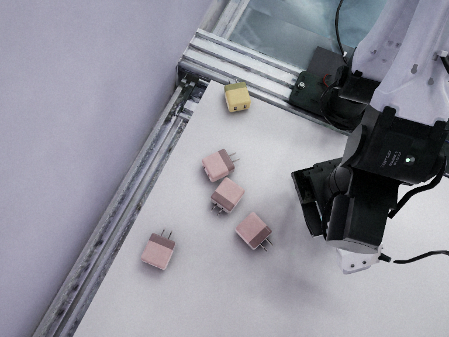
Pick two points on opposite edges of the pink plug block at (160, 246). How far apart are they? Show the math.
True size: about 4.3 cm
Edge pixels: (148, 241), (172, 252)
Apparent size = sqrt((172 - 148)^2 + (252 - 241)^2) = 26 px
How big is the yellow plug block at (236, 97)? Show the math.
True size: about 4.9 cm
Edge pixels: (233, 83), (240, 109)
Apparent size = sqrt((240 - 233)^2 + (109 - 83)^2) = 27 px
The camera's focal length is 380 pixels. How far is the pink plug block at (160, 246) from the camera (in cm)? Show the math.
Distance = focal length * true size / apparent size = 380 * 4.3 / 26 = 62.8 cm
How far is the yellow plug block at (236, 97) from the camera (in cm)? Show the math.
Distance = focal length * true size / apparent size = 380 * 4.9 / 27 = 69.0 cm
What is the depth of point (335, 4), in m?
0.799
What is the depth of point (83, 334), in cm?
57.7
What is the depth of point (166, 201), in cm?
65.0
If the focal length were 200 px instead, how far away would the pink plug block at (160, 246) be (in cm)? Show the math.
Distance = focal length * true size / apparent size = 200 * 4.3 / 26 = 33.1 cm
